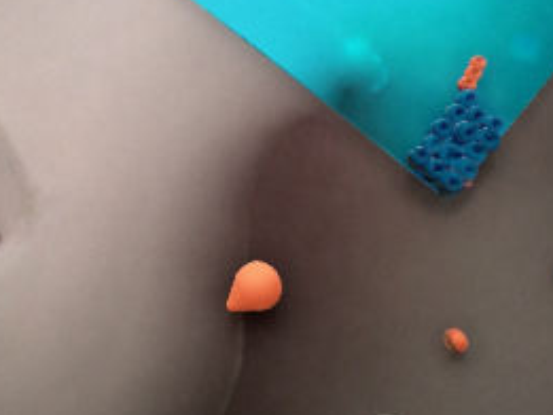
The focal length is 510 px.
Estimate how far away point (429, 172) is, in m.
0.146
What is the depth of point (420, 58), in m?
0.160
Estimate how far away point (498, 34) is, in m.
0.162
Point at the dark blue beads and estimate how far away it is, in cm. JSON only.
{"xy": [462, 113], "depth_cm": 15.1}
